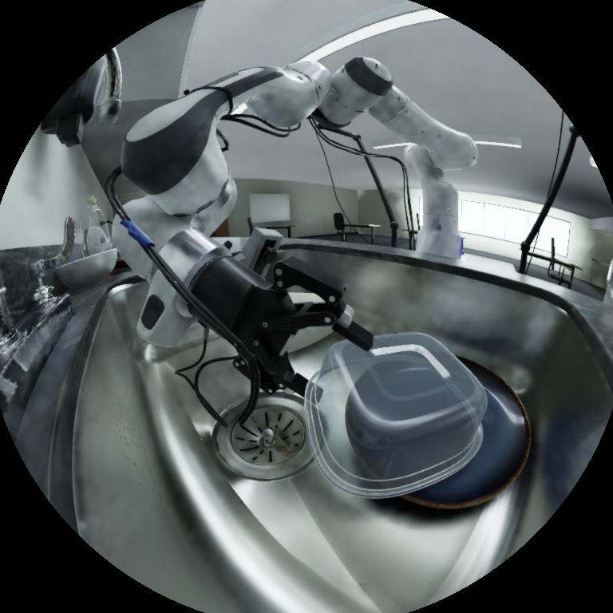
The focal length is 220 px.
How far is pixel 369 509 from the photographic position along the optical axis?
0.123m

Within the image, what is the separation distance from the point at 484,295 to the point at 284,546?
1.184 ft

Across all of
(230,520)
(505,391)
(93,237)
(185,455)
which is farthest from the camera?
(93,237)

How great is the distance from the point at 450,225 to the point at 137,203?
67.9 cm

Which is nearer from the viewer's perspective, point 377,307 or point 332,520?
point 332,520

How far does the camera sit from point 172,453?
0.516 ft

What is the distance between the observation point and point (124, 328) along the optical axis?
0.270m

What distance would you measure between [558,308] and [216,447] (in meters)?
0.434

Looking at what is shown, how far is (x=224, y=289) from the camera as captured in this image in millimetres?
185

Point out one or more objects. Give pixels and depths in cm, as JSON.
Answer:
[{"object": "faucet handle", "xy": [67, 251], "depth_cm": 14.8}, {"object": "clear bottle", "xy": [95, 231], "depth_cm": 39.1}, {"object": "small white bowl", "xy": [70, 277], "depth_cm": 21.4}, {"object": "clear container", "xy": [409, 444], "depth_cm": 11.2}, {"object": "sink drain strainer", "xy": [279, 432], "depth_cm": 23.4}]

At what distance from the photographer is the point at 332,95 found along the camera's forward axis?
0.288m

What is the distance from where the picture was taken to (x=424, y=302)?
32.1 cm

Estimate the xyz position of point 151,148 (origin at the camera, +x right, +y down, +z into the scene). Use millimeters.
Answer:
(-127, -129, 118)

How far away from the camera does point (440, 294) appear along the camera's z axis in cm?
29.6

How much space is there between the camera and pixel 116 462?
7.1 cm

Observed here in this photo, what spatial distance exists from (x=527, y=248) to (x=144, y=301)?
40.13 inches

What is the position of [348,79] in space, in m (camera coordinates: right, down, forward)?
(0.078, -0.422, 0.253)

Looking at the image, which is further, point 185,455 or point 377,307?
point 377,307
